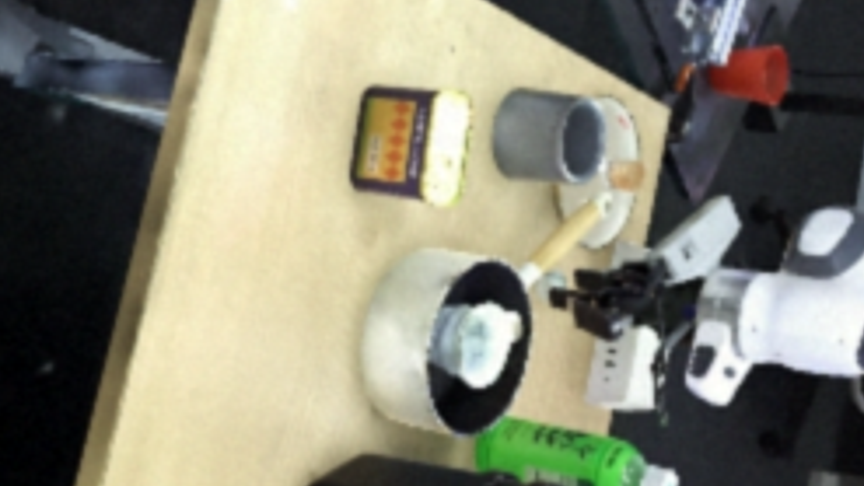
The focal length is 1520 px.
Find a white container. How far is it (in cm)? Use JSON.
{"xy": [480, 354], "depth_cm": 139.5}
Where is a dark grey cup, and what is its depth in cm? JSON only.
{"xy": [540, 131], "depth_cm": 146.5}
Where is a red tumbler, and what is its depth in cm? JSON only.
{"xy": [757, 85], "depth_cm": 189.8}
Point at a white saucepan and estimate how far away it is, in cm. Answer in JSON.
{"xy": [438, 284], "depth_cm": 132.5}
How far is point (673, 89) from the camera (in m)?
1.847
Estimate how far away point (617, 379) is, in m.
1.669
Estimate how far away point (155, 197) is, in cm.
115.1
